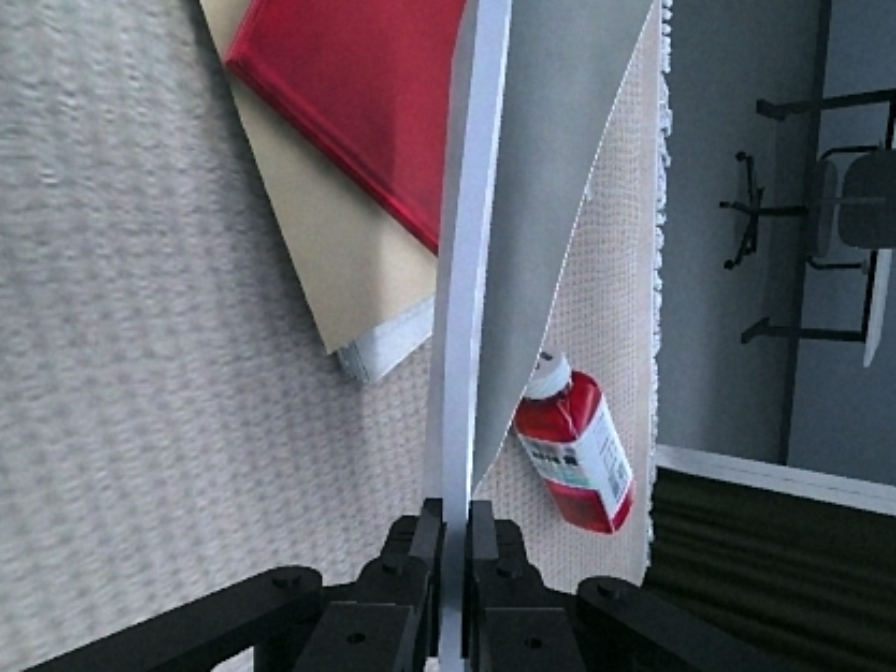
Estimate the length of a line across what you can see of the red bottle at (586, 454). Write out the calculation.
Real span ≈ 7.1 cm
Opposite edges: (541, 478), (618, 438)
Apparent span = √((618 − 541)² + (478 − 438)²) = 87 px
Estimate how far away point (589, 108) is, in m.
0.130
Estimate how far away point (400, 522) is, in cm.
14.3
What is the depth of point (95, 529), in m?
0.230
